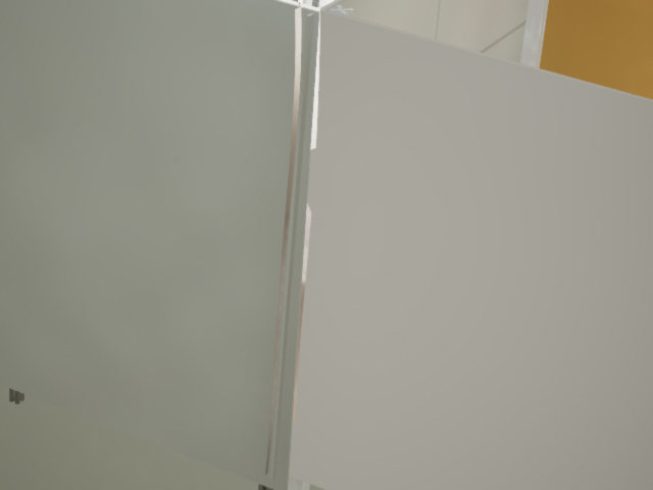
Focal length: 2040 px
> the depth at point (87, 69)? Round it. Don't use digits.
four hundred three centimetres
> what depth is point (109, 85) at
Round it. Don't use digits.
four hundred two centimetres
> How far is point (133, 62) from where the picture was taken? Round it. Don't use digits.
three hundred ninety-seven centimetres
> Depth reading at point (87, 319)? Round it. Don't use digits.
four hundred twenty-eight centimetres
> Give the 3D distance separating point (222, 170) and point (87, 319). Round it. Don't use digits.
fifty-three centimetres
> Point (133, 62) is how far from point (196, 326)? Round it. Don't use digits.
fifty-six centimetres
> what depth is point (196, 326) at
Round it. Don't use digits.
four hundred fourteen centimetres
